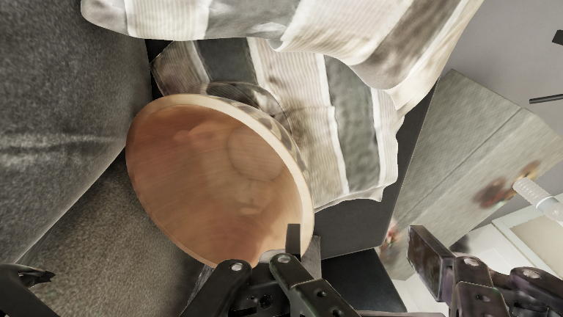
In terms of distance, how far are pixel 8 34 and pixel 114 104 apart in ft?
0.46

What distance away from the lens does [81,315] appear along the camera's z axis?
344mm

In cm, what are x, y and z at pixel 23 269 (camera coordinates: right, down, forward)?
(-8.6, 3.7, 9.4)

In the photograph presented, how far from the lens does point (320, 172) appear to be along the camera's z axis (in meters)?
0.51

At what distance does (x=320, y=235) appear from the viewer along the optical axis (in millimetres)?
920

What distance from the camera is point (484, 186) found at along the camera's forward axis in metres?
1.06

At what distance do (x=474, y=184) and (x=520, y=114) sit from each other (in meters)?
0.28

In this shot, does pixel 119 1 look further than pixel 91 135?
No

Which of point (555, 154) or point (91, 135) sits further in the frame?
point (555, 154)

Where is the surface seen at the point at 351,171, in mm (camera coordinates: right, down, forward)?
(128, 23, 516)

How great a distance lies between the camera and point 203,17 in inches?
9.46

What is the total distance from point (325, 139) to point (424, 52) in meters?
0.19

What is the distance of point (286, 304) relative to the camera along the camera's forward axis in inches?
4.42

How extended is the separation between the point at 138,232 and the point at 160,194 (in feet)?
0.24

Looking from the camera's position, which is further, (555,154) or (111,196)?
(555,154)

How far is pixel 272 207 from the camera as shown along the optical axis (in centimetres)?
52.1

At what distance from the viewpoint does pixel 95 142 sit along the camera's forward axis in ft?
1.10
